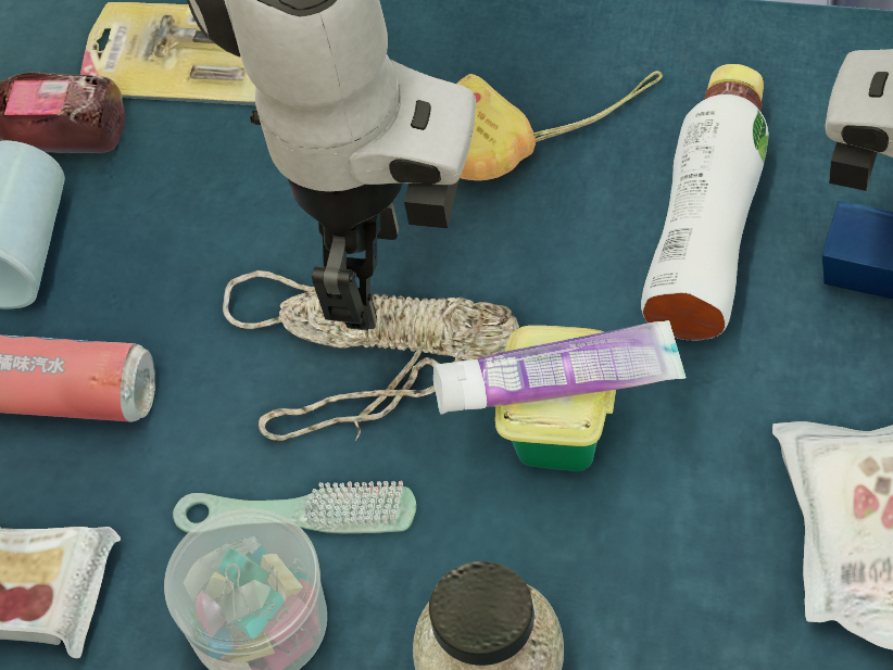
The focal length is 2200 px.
> The purple toothpaste tube: how wide?
roughly 4 centimeters
> How long does the purple toothpaste tube measure from end to end?
roughly 17 centimeters
> Can the hand, opened 2.4 centimeters, get around the white bottle at column 731, row 133? (Y/N)
N
